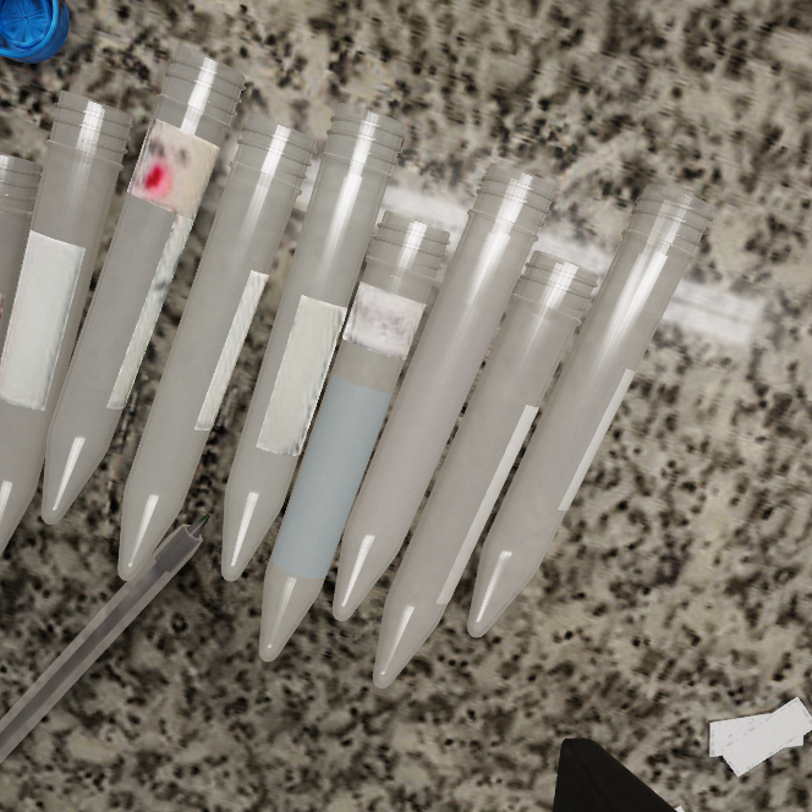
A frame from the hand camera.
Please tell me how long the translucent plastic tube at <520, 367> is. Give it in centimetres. around 11.8 centimetres
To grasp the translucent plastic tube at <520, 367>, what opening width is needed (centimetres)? The translucent plastic tube at <520, 367>: about 1.6 centimetres.
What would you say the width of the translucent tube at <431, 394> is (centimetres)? About 1.6 centimetres, judging by the image.
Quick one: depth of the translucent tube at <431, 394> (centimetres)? Around 20.8 centimetres.
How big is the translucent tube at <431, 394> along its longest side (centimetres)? I'd say 11.7 centimetres.
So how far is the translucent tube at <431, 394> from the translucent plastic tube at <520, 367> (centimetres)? About 2.2 centimetres.
